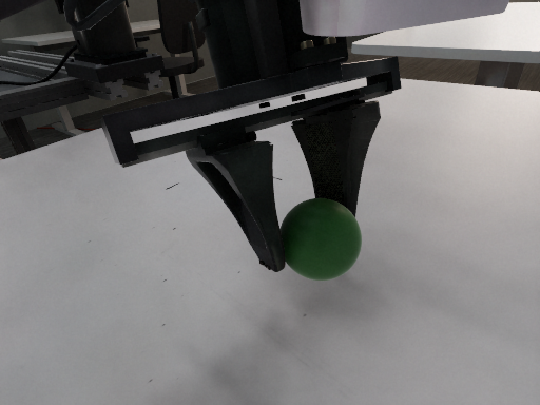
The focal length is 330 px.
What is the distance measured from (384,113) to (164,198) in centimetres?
32.3

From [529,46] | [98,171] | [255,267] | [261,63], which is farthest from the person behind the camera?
[529,46]

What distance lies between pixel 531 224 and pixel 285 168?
0.206m

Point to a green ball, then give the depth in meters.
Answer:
(335, 242), 0.157 meters

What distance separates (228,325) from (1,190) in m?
0.306

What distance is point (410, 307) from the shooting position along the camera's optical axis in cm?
18.4

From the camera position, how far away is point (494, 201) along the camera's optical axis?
0.263 metres

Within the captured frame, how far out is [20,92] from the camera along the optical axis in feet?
1.542

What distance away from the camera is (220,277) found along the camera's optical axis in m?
0.213

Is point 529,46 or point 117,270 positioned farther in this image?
point 529,46

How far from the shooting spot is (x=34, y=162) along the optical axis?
15.37 inches

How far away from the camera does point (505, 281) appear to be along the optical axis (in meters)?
0.195

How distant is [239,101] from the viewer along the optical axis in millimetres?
133

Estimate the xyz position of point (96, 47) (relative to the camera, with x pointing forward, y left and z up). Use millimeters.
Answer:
(492, 260, 231)

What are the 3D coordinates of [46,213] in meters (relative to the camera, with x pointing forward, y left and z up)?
(0.293, 0.199, -0.010)

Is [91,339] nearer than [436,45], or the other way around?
[91,339]

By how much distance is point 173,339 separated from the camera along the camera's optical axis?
0.581ft

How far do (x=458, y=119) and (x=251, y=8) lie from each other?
1.259 ft
